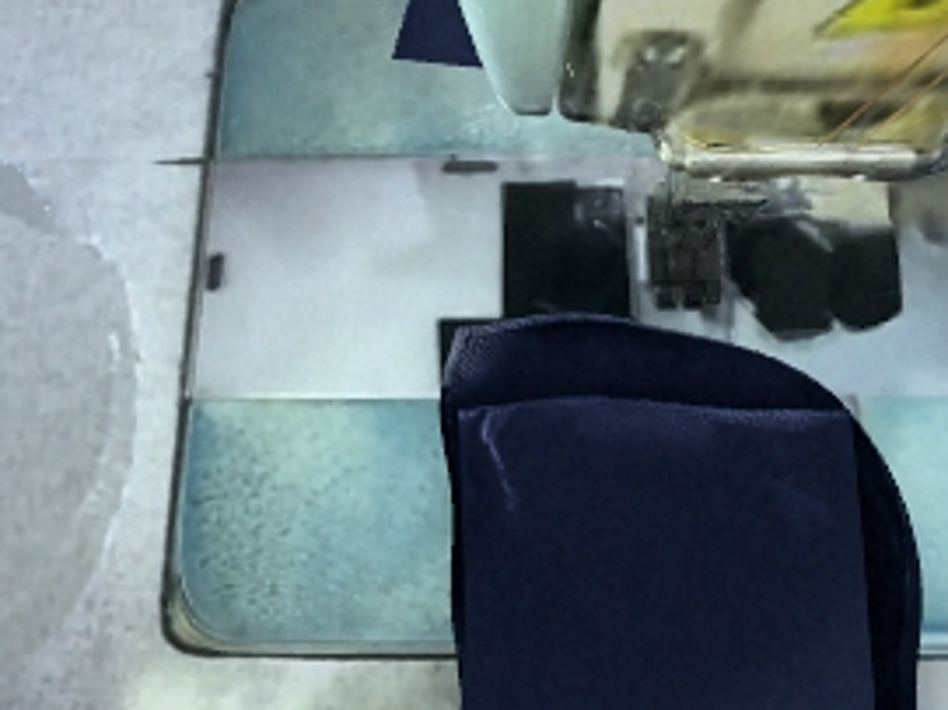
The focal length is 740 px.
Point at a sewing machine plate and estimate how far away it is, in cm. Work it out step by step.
Position in the image: (365, 299)
Edge pixels: (202, 282), (635, 276)
Apparent size = √((635 - 202)² + (282 - 276)²) = 433 px
Physical size ≈ 10.8 cm
Distance from the camera = focal length × physical size / apparent size = 740 × 10.8 / 433 = 18.5 cm
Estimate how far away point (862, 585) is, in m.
0.159
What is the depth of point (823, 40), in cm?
8.2
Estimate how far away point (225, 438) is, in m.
0.177
